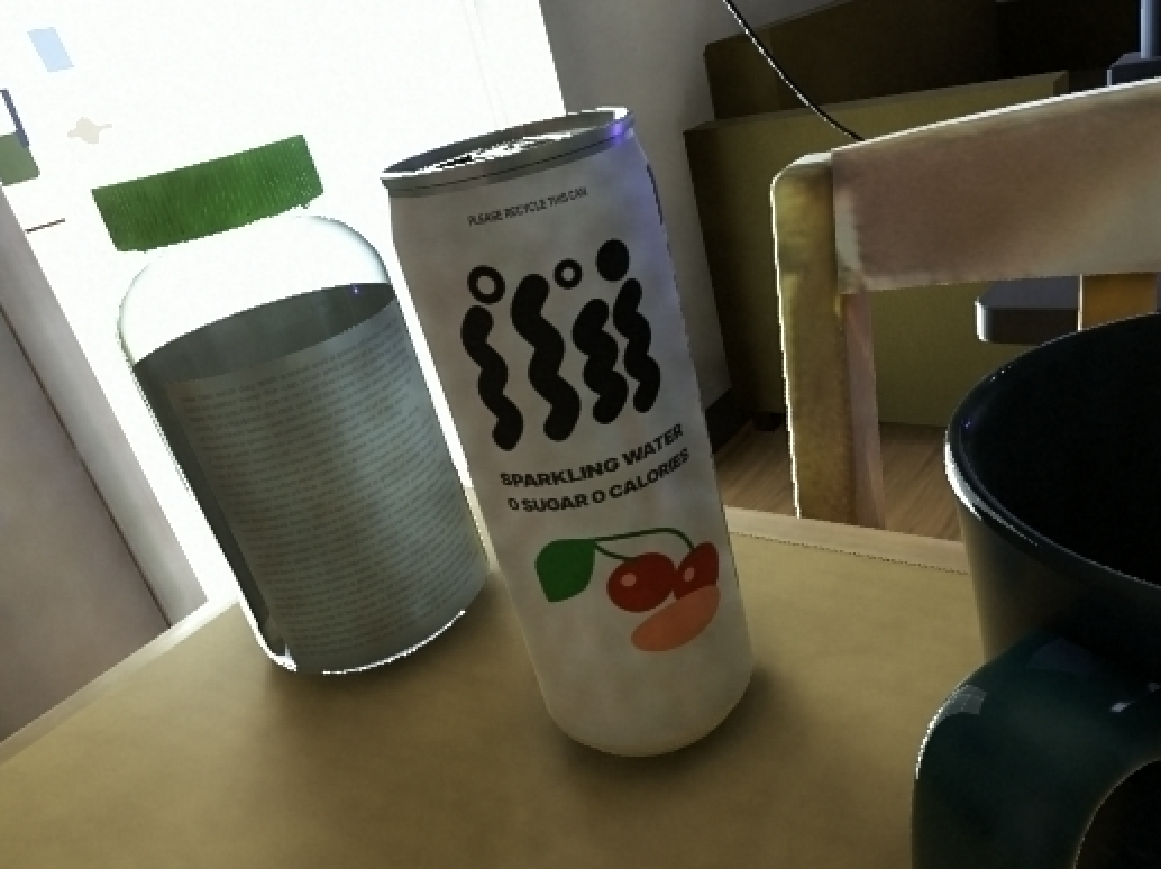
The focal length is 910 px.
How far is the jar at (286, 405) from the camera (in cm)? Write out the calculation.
Real size ≈ 13.4 cm
Opposite edges: (227, 231), (375, 664)
Size in pixels = sqrt((375 - 227)^2 + (664 - 231)^2) = 458 px
Distance = focal length * real size / size in pixels = 910 * 13.4 / 458 = 26.6 cm
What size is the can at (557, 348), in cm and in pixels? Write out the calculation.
Real size ≈ 14.7 cm
Opposite edges: (502, 128), (659, 754)
Size in pixels = sqrt((659 - 502)^2 + (754 - 128)^2) = 645 px
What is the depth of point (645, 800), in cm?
21.6
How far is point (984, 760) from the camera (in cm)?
11.3
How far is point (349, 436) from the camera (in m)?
0.26
